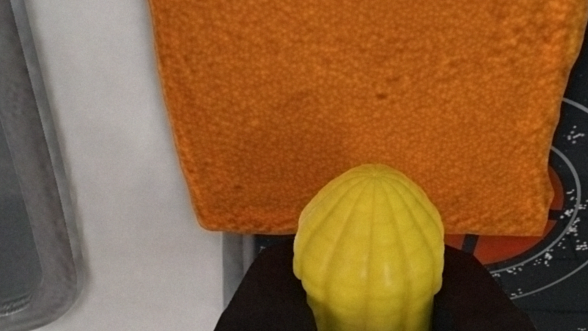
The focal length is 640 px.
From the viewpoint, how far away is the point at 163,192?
205mm

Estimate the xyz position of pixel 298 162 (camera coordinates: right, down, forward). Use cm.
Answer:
(0.1, -0.1, 17.4)

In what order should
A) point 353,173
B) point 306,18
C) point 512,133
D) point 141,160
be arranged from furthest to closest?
point 141,160 > point 512,133 > point 306,18 > point 353,173

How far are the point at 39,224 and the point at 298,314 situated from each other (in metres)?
0.121

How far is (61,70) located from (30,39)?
1.1cm

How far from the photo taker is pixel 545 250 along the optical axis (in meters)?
0.207

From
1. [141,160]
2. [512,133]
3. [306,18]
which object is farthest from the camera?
[141,160]

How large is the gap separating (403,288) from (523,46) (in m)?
0.071

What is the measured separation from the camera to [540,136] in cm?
16.9

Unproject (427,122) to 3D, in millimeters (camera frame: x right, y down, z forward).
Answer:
(35, -11, 166)

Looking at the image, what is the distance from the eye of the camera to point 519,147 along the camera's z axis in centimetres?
17.1

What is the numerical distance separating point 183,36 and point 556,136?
10.6cm

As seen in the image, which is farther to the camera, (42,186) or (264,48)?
(42,186)

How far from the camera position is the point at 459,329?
117 mm

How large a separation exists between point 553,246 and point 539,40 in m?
0.083

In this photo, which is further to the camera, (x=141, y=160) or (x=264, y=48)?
(x=141, y=160)

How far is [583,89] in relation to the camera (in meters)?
0.169

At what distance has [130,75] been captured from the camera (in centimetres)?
17.9

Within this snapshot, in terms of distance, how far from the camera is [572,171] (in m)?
0.186

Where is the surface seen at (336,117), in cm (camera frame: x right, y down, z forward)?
(1.1, -1.2, 16.5)

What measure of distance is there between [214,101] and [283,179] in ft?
0.100

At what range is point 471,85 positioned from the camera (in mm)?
159

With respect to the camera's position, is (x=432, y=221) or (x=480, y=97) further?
(x=480, y=97)
